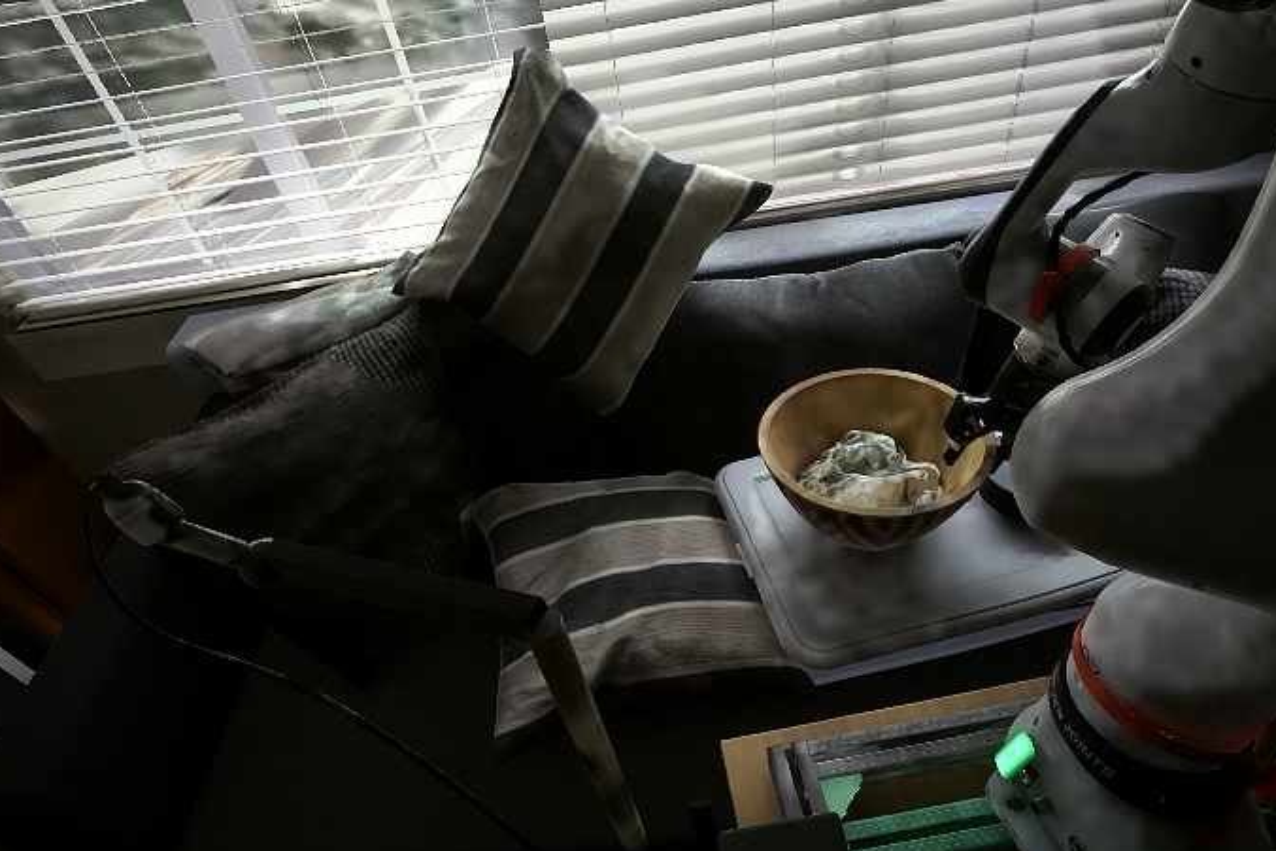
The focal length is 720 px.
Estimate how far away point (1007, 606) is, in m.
0.929
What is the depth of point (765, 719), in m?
1.034
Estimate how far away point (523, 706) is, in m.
0.943
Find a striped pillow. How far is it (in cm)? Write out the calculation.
Pixel: (552, 210)
Endpoints: (472, 173), (681, 296)
Span in pixels = √((681 − 472)² + (296 − 173)²) = 243 px
Real span ≈ 37.6 cm
Distance from the camera = focal length × real span / span in pixels = 720 × 37.6 / 243 = 111.4 cm
